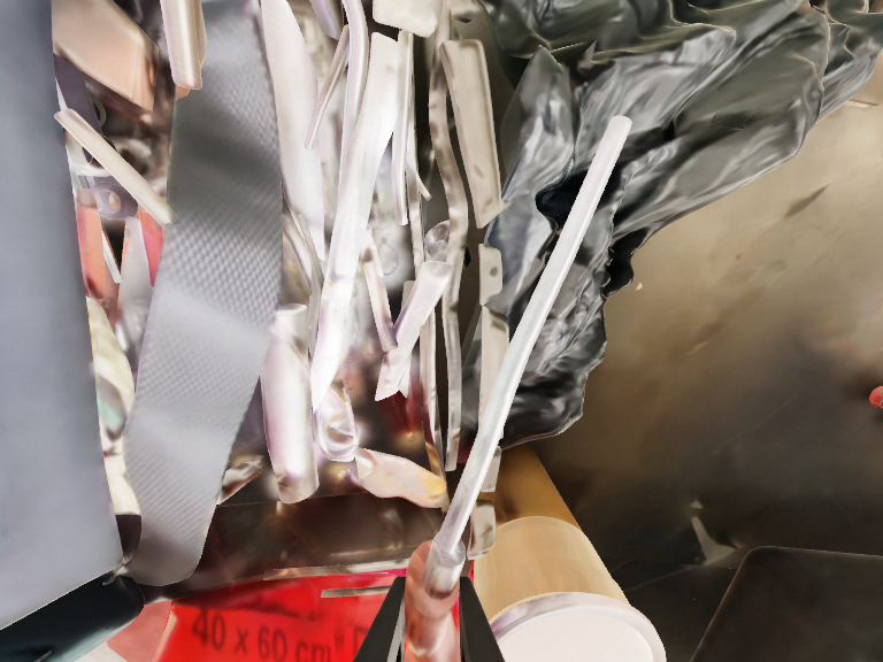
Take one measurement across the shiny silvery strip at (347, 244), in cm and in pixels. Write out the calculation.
Real size ≈ 15.2 cm
Edge pixels: (312, 410), (392, 39)
Size in the image = √((392 − 312)² + (410 − 39)²) = 380 px
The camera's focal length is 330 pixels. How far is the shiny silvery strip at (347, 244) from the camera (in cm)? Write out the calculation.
Distance from the camera = focal length × real size / size in the image = 330 × 15.2 / 380 = 13.2 cm
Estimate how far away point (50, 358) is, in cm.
12.1
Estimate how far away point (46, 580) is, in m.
0.14
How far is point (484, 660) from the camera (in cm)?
7.3
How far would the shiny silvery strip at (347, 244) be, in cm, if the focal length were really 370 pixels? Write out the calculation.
Distance from the camera = focal length × real size / size in the image = 370 × 15.2 / 380 = 14.8 cm
